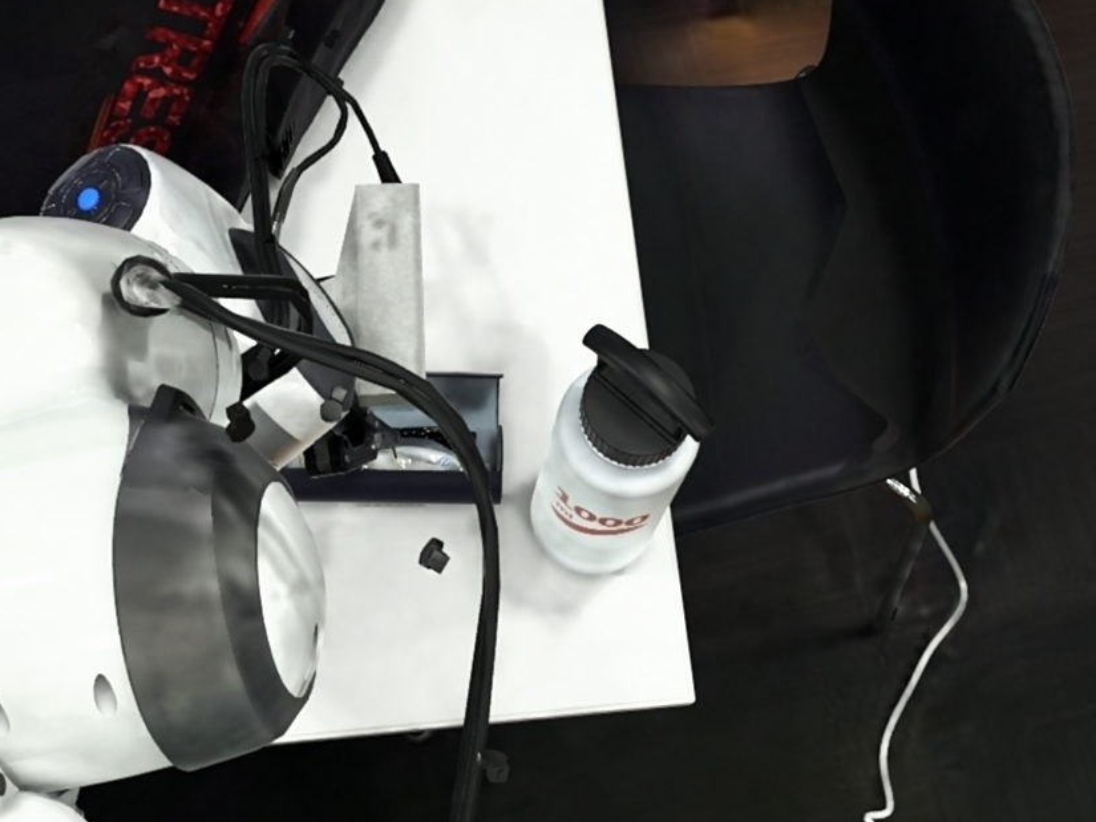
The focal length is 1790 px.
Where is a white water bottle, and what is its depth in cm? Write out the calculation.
Location: (585, 515)
Opposite edges: (547, 447), (665, 512)
Apparent span = √((665 - 547)² + (512 - 447)²) = 135 px
Actual span ≈ 9.2 cm
Distance = focal length · actual span / apparent span = 1790 · 9.2 / 135 = 122.0 cm
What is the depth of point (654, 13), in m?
2.23
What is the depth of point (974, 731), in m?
2.06
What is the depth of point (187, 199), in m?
0.91
